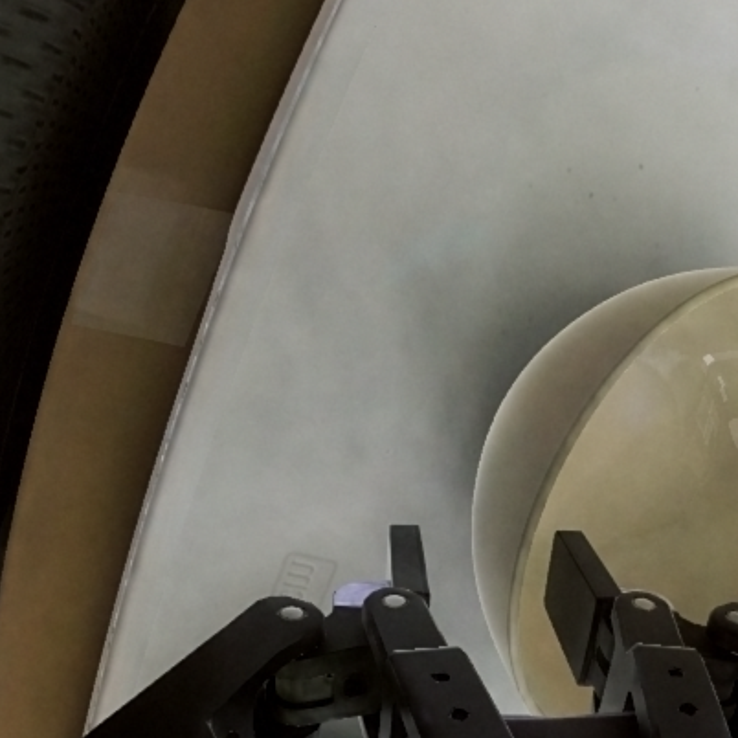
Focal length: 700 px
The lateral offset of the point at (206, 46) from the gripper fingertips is eight centimetres to the left.
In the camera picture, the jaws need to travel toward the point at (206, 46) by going up.
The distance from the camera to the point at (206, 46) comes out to nineteen centimetres.
